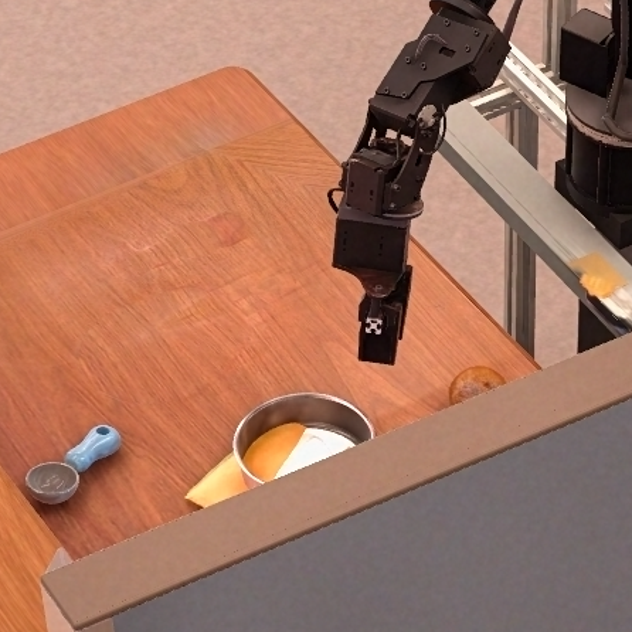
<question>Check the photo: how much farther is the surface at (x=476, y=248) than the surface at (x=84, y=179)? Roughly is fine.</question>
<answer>Approximately 0.9 meters.</answer>
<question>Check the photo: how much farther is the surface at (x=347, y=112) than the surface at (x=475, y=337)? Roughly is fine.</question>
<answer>Approximately 1.2 meters.</answer>
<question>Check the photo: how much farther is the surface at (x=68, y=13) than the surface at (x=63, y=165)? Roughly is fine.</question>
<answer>Approximately 1.2 meters.</answer>
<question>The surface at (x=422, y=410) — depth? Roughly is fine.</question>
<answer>Approximately 2.2 meters.</answer>
